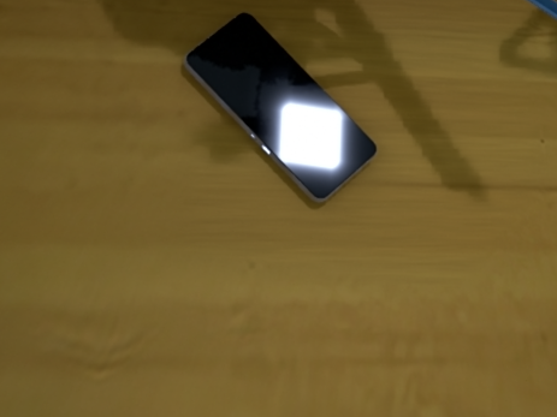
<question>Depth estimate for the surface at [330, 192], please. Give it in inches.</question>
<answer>43.4 inches</answer>
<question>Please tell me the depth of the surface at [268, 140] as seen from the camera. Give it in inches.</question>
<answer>43.5 inches</answer>
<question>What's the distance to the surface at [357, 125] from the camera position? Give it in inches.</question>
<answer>44.5 inches</answer>
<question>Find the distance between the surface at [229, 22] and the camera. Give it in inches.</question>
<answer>44.7 inches</answer>
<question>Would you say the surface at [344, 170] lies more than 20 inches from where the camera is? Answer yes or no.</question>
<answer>yes</answer>
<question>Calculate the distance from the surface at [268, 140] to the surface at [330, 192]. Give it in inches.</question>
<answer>2.5 inches</answer>
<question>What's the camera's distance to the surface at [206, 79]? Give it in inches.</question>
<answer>43.7 inches</answer>
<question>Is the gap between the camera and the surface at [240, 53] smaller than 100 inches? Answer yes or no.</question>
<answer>yes</answer>
